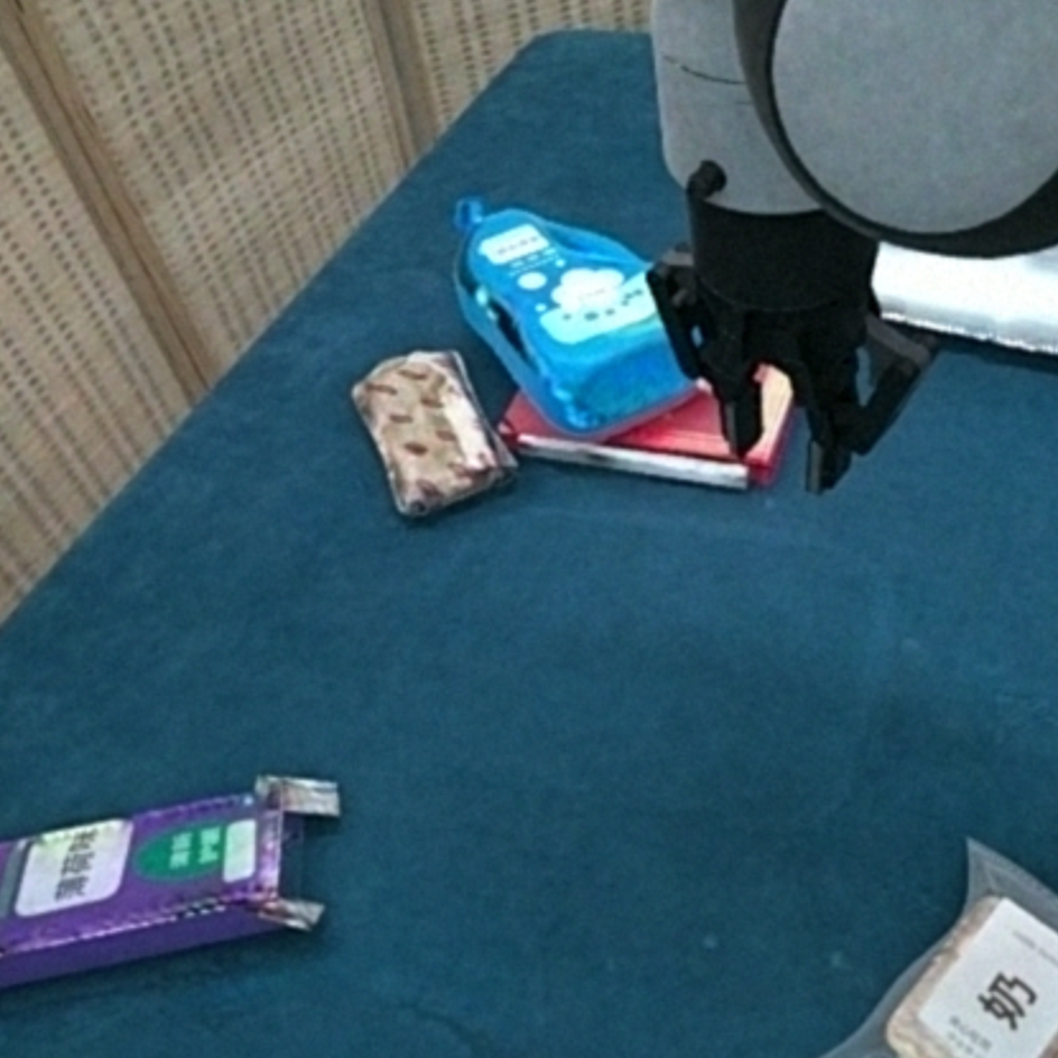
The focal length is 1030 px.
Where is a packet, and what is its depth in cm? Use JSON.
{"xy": [447, 437], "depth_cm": 72.7}
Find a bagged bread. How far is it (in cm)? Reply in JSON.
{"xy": [1049, 977], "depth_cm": 43.9}
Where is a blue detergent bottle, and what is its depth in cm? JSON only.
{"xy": [572, 317], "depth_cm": 70.0}
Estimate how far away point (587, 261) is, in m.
0.742
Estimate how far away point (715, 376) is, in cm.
48.2
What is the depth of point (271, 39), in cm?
120.2
